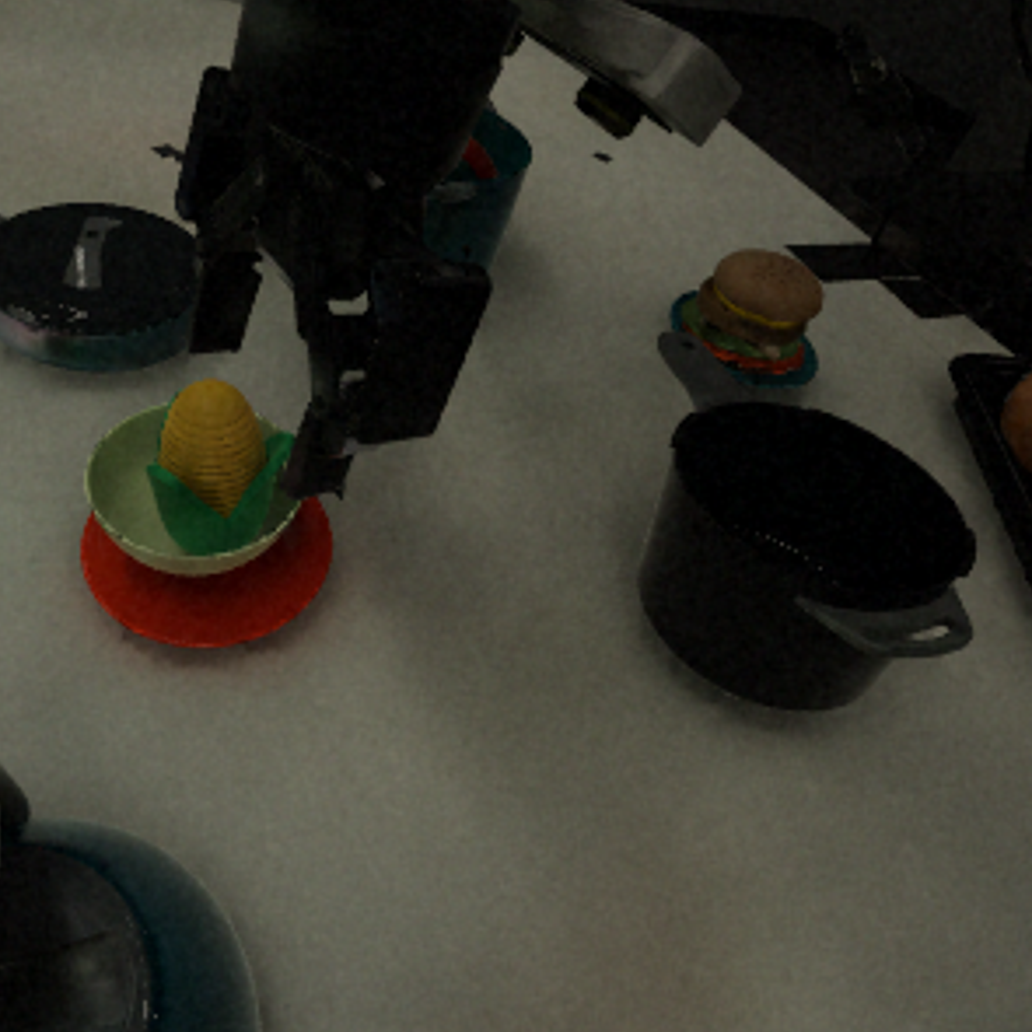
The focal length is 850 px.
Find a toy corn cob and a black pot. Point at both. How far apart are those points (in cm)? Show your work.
Toy corn cob: at (225, 509), depth ~ 31.8 cm
Black pot: at (764, 585), depth ~ 30.4 cm
Offset in the image plane ~ 19.8 cm
Depth offset = 31.8 - 30.4 = 1.4 cm
Total distance = sqrt(offset in the image plane**2 + depth offset**2) = sqrt(19.8**2 + 1.4**2) = 19.8 cm
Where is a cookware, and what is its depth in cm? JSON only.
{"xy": [99, 292], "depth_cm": 40.6}
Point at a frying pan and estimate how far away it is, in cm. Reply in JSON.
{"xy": [54, 355], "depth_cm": 40.2}
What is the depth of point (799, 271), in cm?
50.5
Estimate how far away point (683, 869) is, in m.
0.303
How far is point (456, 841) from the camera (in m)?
0.293
